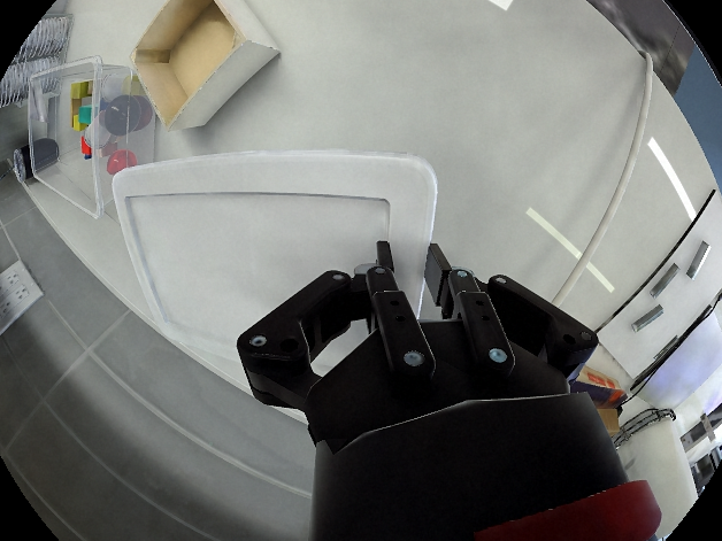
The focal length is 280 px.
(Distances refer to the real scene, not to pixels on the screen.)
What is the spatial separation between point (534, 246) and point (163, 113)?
1.395 feet

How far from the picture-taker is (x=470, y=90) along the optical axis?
0.671ft

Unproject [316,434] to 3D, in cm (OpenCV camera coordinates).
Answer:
(-1.1, 4.1, 6.1)

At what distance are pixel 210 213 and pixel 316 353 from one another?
13.7 centimetres

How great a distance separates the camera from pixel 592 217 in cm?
22.9

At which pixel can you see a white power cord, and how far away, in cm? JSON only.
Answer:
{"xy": [640, 122], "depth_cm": 13.5}

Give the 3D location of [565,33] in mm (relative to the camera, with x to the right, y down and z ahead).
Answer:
(192, -223, 145)

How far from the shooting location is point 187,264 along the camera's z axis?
0.211 metres

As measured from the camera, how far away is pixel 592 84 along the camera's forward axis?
16.2 centimetres

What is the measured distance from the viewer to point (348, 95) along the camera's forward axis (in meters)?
0.231

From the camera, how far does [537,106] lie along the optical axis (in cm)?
19.4

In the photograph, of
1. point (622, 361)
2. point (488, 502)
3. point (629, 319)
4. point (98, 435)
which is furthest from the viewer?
point (622, 361)

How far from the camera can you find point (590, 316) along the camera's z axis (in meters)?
0.287

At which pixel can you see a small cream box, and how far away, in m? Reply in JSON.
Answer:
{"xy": [213, 36], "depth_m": 0.207}

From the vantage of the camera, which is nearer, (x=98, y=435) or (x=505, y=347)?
(x=505, y=347)

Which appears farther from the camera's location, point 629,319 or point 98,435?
point 629,319

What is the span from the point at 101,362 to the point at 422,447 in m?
0.427

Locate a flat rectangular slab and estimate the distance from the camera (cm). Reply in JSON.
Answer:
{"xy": [652, 392], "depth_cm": 30.8}

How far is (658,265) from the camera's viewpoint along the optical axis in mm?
223

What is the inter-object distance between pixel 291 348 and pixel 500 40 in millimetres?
289
